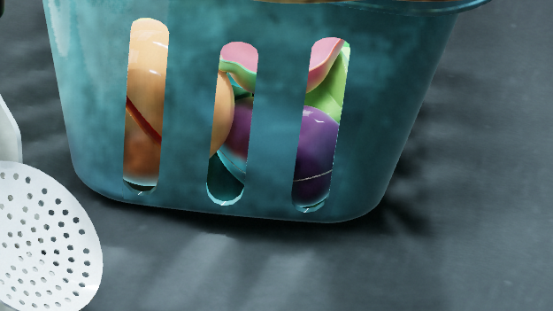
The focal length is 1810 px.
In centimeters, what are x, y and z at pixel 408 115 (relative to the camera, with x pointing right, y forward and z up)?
(4.8, 65.2, 1.4)

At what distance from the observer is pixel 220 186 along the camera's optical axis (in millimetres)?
693

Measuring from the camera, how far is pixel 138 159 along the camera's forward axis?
2.162ft

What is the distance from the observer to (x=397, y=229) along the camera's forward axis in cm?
68.4

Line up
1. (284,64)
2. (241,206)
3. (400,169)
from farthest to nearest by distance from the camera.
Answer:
(400,169) > (241,206) > (284,64)

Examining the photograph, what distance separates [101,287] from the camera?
24.83 inches

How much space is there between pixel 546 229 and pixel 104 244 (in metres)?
0.171

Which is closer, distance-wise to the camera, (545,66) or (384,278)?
(384,278)

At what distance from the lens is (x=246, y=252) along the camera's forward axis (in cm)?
65.9

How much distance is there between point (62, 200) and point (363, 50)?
12.1 centimetres

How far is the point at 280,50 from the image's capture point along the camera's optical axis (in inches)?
24.42

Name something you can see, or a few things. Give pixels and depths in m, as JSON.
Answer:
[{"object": "toy skimmer", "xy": [84, 241], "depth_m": 0.566}]

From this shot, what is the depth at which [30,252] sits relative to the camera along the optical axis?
55.5 centimetres

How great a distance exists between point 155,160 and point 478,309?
12.8cm

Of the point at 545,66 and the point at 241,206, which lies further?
the point at 545,66

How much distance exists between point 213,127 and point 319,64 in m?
0.046

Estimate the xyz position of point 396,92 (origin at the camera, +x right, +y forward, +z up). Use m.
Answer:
(0.042, 0.637, 0.022)

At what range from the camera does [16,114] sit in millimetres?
729
